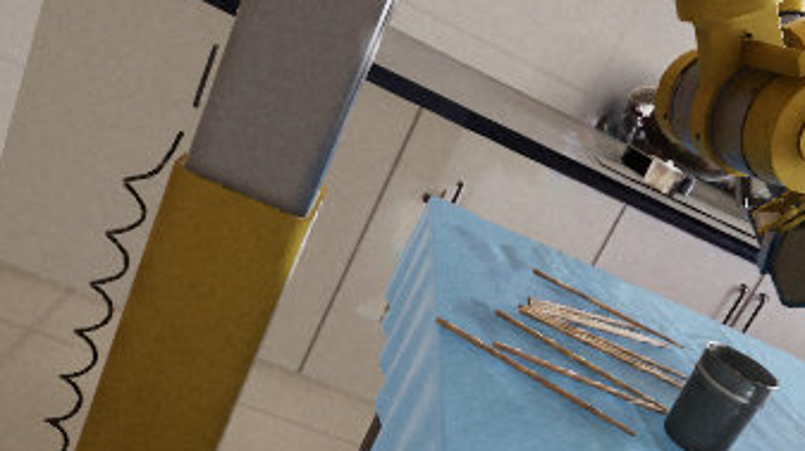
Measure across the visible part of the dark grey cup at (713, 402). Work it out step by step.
Physical span ≈ 7.4 cm
Edge pixels: (683, 385), (749, 422)
Span in the image = √((749 − 683)² + (422 − 385)²) = 76 px
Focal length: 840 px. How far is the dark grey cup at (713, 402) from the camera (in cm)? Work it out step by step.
Distance from the camera = focal length × physical span ÷ span in the image = 840 × 7.4 ÷ 76 = 81.8 cm
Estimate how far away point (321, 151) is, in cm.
91.5
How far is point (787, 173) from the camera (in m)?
0.528
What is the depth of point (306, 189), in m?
0.932
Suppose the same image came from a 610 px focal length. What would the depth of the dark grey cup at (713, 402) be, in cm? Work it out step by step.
Distance from the camera = focal length × physical span ÷ span in the image = 610 × 7.4 ÷ 76 = 59.4 cm
